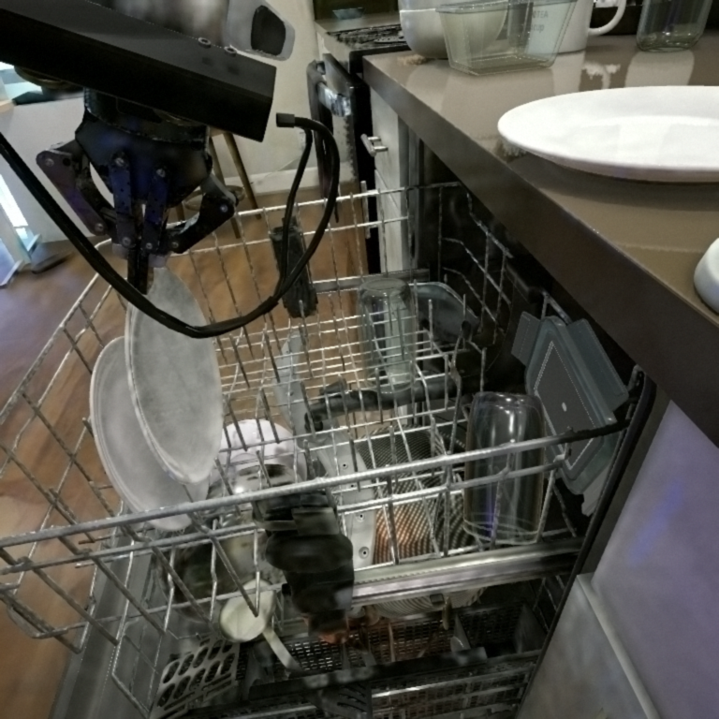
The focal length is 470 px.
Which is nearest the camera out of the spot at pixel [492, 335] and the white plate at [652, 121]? The white plate at [652, 121].
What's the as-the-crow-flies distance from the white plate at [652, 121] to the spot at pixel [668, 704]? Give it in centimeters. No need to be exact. 35 centimeters.
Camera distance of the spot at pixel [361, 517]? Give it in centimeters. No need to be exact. 50 centimeters.
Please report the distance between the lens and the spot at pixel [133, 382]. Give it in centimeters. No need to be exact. 34 centimeters.
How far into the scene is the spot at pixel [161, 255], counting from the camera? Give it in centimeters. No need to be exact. 36 centimeters.
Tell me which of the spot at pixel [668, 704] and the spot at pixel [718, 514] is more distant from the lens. The spot at pixel [668, 704].
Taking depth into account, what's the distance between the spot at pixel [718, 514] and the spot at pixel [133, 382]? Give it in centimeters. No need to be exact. 34 centimeters.
